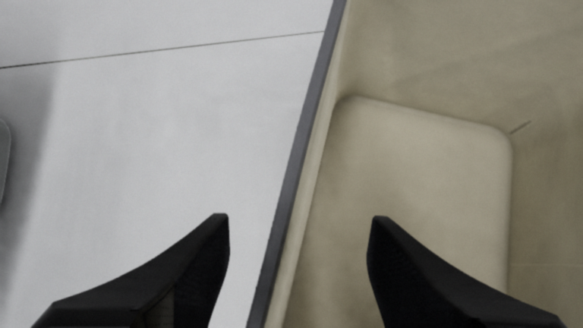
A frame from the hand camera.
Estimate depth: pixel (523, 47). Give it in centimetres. 28.2 cm
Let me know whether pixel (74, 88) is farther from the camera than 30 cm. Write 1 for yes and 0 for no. 1
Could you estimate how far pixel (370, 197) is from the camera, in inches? 14.1 in
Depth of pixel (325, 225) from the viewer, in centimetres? 34.8 cm
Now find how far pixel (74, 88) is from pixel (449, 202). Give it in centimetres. 47.4 cm
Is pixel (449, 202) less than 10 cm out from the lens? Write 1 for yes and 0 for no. 0
